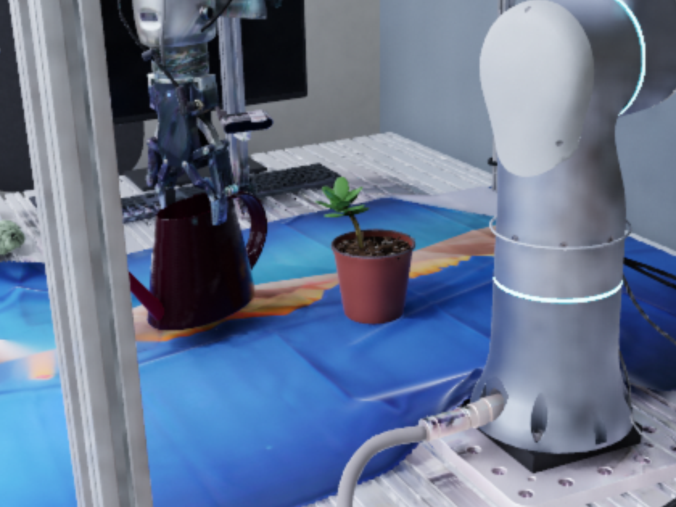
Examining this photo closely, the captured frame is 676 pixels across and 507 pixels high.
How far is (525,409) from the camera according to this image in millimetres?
1101

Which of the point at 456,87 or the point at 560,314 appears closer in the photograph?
the point at 560,314

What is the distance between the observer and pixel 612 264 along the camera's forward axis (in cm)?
106.7

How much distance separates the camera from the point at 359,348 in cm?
140.4

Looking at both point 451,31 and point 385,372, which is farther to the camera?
point 451,31

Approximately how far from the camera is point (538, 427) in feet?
3.635

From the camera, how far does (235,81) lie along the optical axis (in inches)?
73.69

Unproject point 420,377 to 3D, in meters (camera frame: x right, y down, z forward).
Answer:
(0.098, 0.148, 1.327)

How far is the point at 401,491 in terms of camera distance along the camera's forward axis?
1.099m

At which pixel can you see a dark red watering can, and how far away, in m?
(221,282), 1.416 m

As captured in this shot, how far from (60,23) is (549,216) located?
611 mm

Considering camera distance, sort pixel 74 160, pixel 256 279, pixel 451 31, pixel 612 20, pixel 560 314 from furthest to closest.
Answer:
1. pixel 451 31
2. pixel 256 279
3. pixel 560 314
4. pixel 612 20
5. pixel 74 160

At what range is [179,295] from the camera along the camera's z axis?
1.386 metres

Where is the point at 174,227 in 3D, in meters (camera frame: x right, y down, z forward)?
(-0.205, -0.032, 1.374)

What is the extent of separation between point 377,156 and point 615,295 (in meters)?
1.218

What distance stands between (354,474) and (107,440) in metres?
0.484

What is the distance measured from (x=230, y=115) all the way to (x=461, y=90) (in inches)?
22.69

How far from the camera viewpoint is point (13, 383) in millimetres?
1333

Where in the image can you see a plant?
(369, 266)
